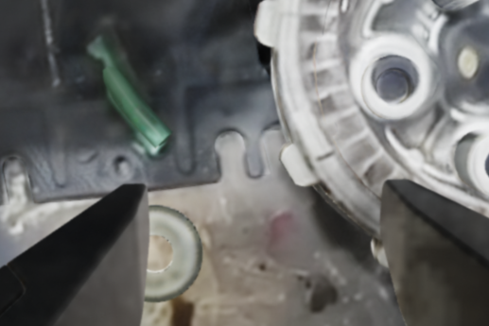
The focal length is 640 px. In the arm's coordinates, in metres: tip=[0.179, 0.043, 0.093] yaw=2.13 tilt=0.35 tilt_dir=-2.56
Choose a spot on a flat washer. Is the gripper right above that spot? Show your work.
Flat washer: pixel (177, 283)
Spot straight below the gripper: (246, 162)
Offset right in the picture ≈ -0.021 m
Offset up in the picture ≈ -0.036 m
Picture right, in the arm's axes = (cos(yaw), sin(yaw)) = (cos(2.13), sin(2.13)) = (-0.531, 0.848)
Picture up, in the arm's axes = (-sin(yaw), cos(yaw)) = (-0.848, -0.531)
Move = offset right × picture right + offset up × picture up = -0.021 × (-0.531, 0.848) + (-0.036) × (-0.848, -0.531) = (0.042, 0.001) m
New position = tip + move = (0.179, 0.043) + (0.042, 0.001) = (0.221, 0.044) m
Length of the move = √(0.042² + 0.001²) = 0.042 m
Lined up (within 0.02 m)? 0.042 ≥ 0.02, so no
